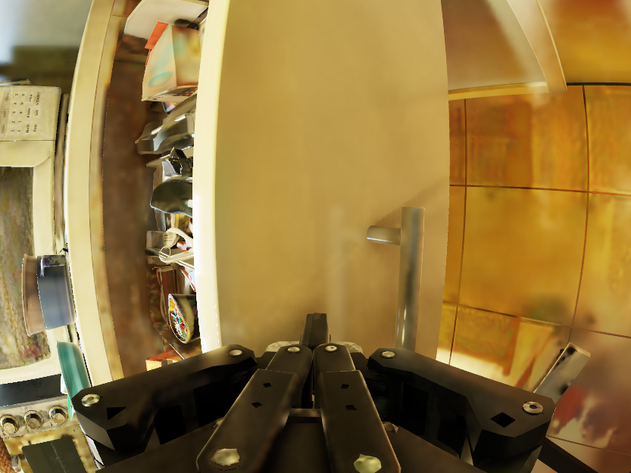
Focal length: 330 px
The camera sees the point at (284, 161) at a depth of 14 cm.
In this photo, of the point at (232, 350) and the point at (89, 177), the one closer to the camera is the point at (232, 350).
The vector from the point at (284, 161) to the point at (502, 45) has a length of 64 cm.
The image puts the point at (510, 390) at a depth of 7 cm.
The image puts the point at (42, 244) at a depth of 44 cm.
